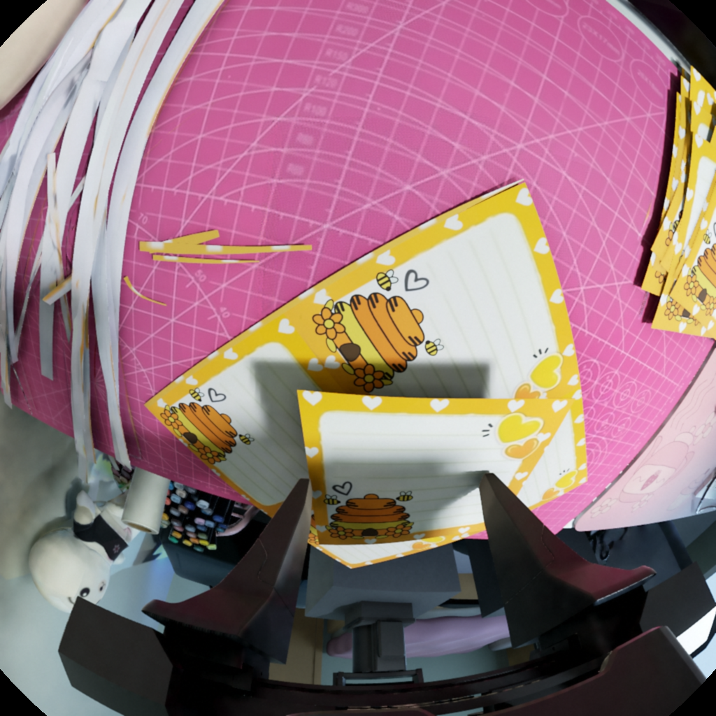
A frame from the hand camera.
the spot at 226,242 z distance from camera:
4.0 inches
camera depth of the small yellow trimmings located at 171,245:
3.8 inches
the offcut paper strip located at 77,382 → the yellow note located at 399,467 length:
6.3 inches
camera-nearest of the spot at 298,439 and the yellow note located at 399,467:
the yellow note located at 399,467
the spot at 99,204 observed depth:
3.2 inches
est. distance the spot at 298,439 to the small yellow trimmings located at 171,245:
3.8 inches
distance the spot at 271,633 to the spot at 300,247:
4.7 inches
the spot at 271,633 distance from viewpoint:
2.7 inches
